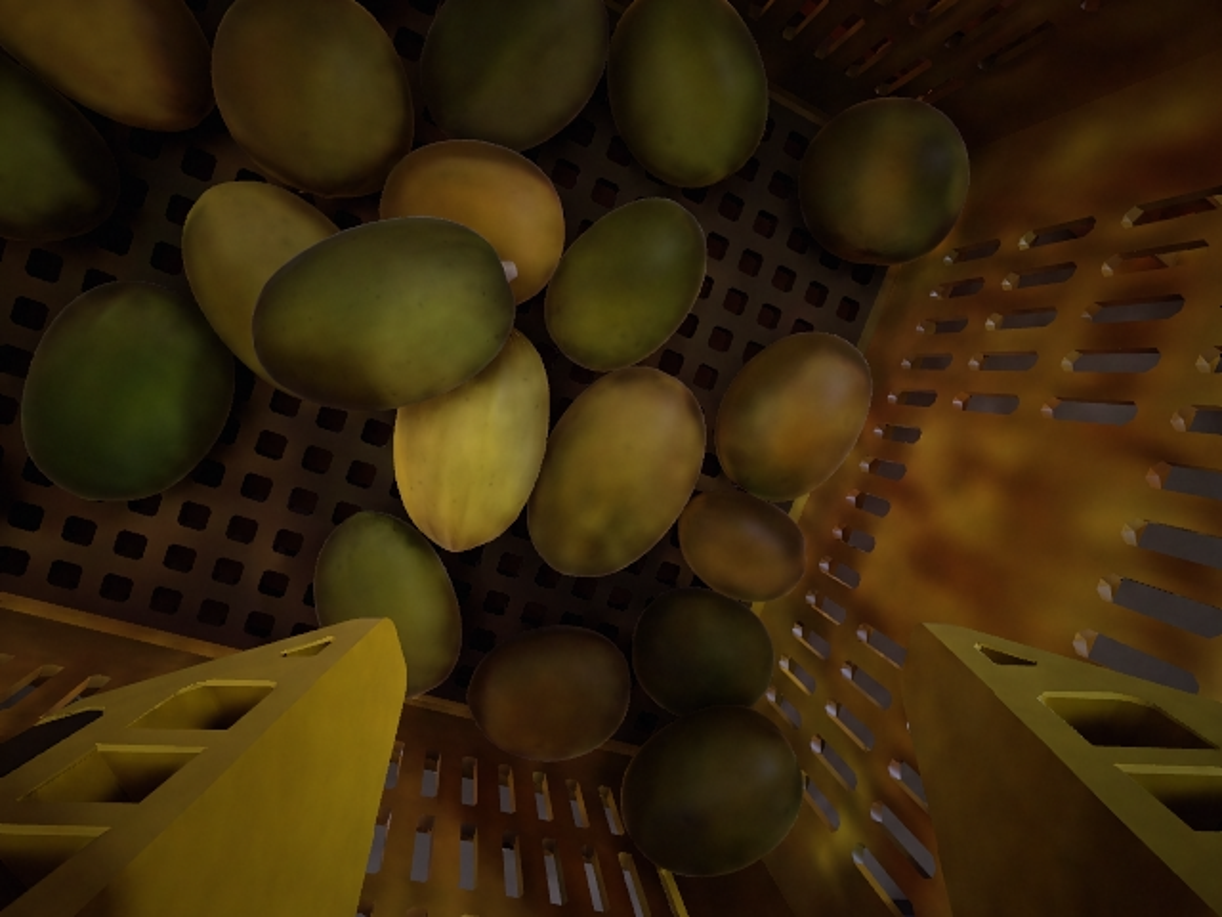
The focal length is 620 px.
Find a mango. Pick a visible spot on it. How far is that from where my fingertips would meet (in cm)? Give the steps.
Where the fingertips would meet: at (647, 641), depth ≈ 9.3 cm
Mango: at (764, 415), depth ≈ 26.1 cm
Forward = object depth - fingertip depth = 26.1 - 9.3 = 16.8 cm
Right of the fingertips ≈ 5.9 cm
Down from the fingertips ≈ -4.5 cm
Distance = √(forward² + right² + down²) = √(16.8² + 5.9² + (-4.5)²) = 18.4 cm
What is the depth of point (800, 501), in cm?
31.7
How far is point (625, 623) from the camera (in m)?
0.307
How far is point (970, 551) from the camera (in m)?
0.214
